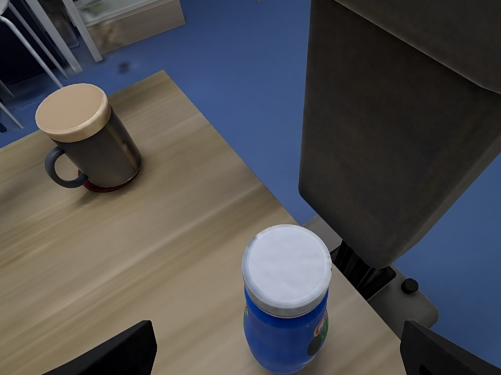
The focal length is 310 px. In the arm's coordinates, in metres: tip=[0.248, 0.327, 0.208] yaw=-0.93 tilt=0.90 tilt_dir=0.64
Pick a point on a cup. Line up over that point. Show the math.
Cup: at (79, 105)
Spot straight below the gripper: (280, 362)
Offset right in the image ~ -0.227 m
Offset up in the image ~ 0.271 m
Image right, in the arm's axes = (cos(yaw), sin(yaw)) = (cos(-0.93), sin(-0.93)) = (0.598, -0.802)
Image up, in the arm's axes = (-sin(yaw), cos(yaw)) = (0.802, 0.598)
Move = offset right * image right + offset up * image up = -0.227 * (0.598, -0.802) + 0.271 * (0.802, 0.598) = (0.082, 0.344) m
New position = tip + move = (0.248, 0.327) + (0.082, 0.344) = (0.330, 0.671) m
Length of the move = sqrt(0.082**2 + 0.344**2) = 0.354 m
Lined up before the move (within 0.02 m)? 0.354 >= 0.02, so no
